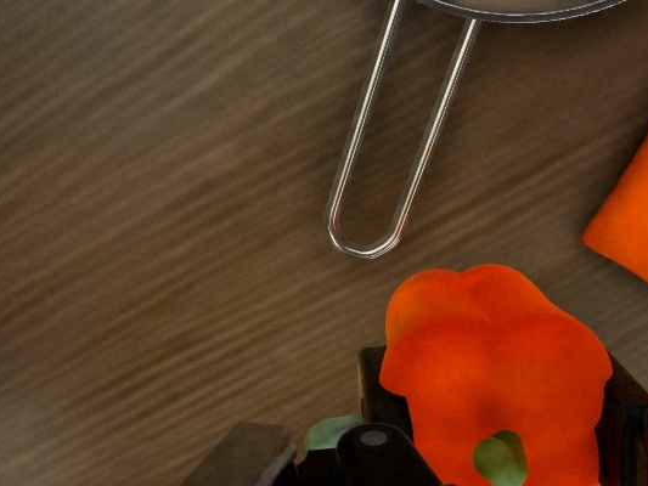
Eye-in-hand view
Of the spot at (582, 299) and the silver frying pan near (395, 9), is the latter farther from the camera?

No.

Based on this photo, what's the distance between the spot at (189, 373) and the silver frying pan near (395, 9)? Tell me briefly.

About 5.2 inches.

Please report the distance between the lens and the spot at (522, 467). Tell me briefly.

Estimated at 4.9 inches.

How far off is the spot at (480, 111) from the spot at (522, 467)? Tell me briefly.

4.8 inches

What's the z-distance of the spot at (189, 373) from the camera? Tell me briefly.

Maybe 9.7 inches.

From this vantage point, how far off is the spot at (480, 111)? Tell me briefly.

Looks like 8.7 inches.

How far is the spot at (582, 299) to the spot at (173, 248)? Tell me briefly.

~5.1 inches

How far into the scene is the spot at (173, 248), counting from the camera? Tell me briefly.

Roughly 9.2 inches from the viewpoint.

